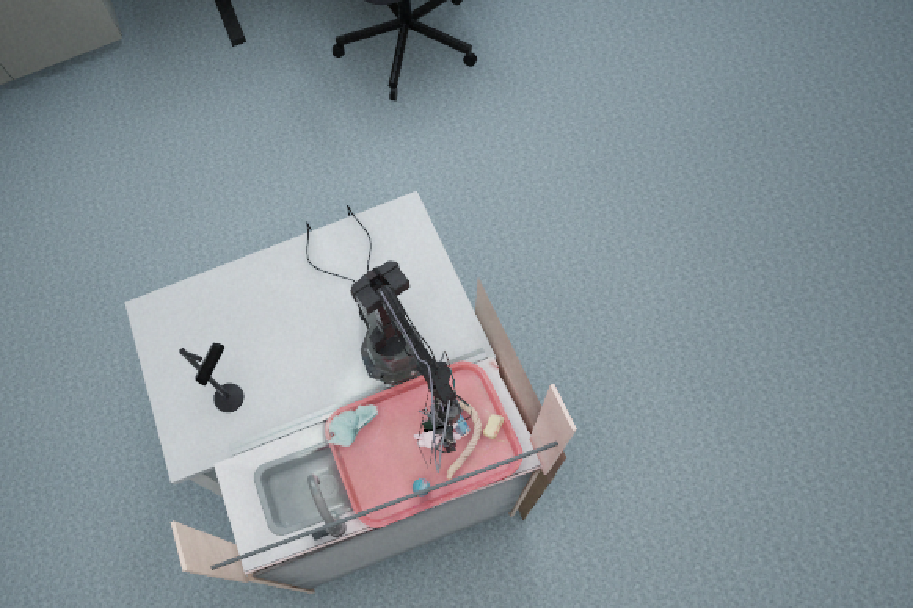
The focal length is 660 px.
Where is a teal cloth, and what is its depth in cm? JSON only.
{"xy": [350, 428], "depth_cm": 159.1}
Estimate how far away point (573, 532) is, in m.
2.169
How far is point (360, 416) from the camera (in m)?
1.580
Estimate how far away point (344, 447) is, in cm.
157.8
